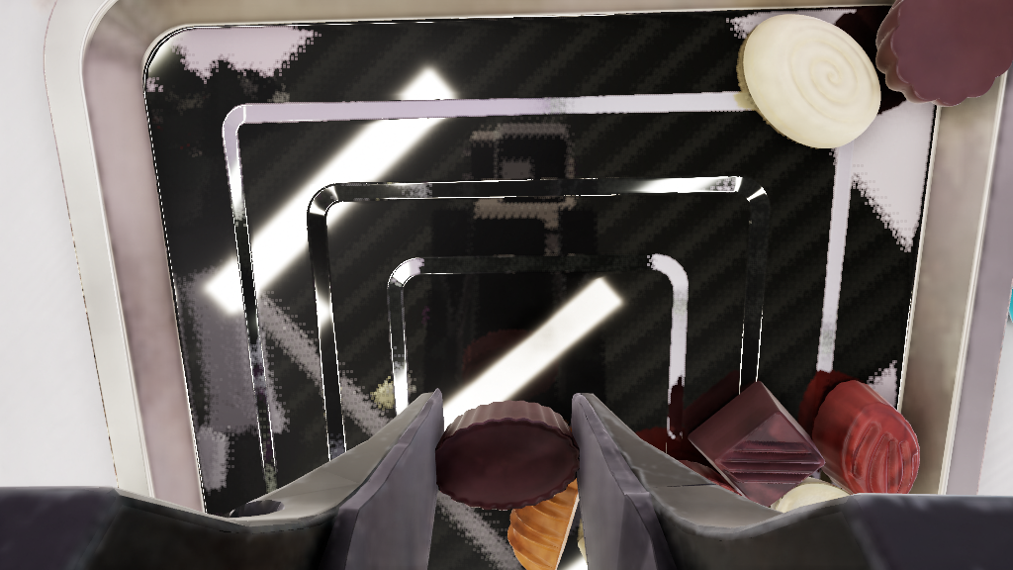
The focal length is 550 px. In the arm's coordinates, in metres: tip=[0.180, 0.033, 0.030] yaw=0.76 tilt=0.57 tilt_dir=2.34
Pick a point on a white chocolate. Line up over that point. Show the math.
White chocolate: at (833, 70)
Going straight down, the gripper lands at: (507, 354)
Gap right in the picture ~ 0.083 m
Gap up in the picture ~ 0.078 m
Picture right, in the arm's axes = (cos(yaw), sin(yaw)) = (cos(0.76), sin(0.76)) = (0.725, 0.689)
Picture up, in the arm's axes = (-sin(yaw), cos(yaw)) = (-0.689, 0.725)
Move = gap right * picture right + gap up * picture up = 0.083 * (0.725, 0.689) + 0.078 * (-0.689, 0.725) = (0.006, 0.114) m
Goal = tip + move = (0.180, 0.033) + (0.006, 0.114) = (0.186, 0.147) m
Distance to move = sqrt(0.006**2 + 0.114**2) = 0.114 m
Lined up before the move (within 0.02 m)? 0.114 >= 0.02, so no
